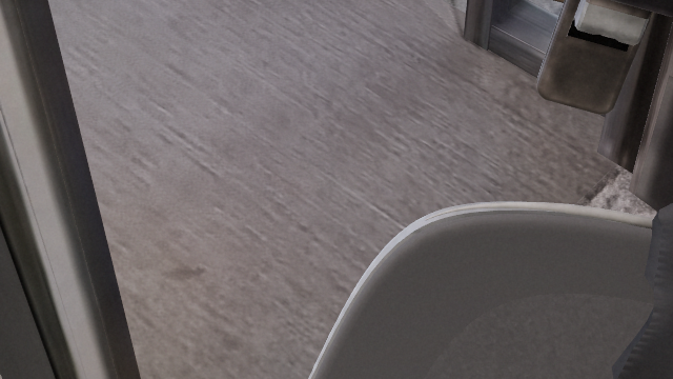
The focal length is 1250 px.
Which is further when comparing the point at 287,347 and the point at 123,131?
the point at 123,131

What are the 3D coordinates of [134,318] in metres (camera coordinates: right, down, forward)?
(-0.285, 0.181, 1.756)

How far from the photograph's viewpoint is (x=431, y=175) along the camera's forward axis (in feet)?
6.293

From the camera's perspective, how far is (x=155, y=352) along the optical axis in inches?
67.72

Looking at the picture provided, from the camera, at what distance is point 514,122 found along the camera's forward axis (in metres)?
1.986

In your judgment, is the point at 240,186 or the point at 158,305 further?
the point at 240,186

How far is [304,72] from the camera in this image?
2063 mm

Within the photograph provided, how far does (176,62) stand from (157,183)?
0.263 metres

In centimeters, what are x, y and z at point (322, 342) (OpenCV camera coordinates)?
(-2.0, 21.2, 172.7)

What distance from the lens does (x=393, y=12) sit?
7.066ft

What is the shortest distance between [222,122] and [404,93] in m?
0.299

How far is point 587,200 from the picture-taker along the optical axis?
1.883 m

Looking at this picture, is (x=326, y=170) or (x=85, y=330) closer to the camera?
(x=85, y=330)

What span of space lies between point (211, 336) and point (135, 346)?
106 millimetres

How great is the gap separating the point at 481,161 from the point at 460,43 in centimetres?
26.3

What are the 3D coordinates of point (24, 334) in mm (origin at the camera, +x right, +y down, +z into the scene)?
(-234, 108, 936)

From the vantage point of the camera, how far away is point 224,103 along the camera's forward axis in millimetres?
2019

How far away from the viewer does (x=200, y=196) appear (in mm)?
1896

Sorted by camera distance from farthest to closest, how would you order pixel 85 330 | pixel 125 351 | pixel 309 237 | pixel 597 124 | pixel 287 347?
pixel 597 124, pixel 309 237, pixel 287 347, pixel 125 351, pixel 85 330

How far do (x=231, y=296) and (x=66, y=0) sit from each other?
2.317 feet

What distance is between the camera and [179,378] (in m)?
1.693

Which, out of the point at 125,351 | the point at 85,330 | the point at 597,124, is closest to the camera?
the point at 85,330

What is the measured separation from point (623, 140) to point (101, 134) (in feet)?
2.661
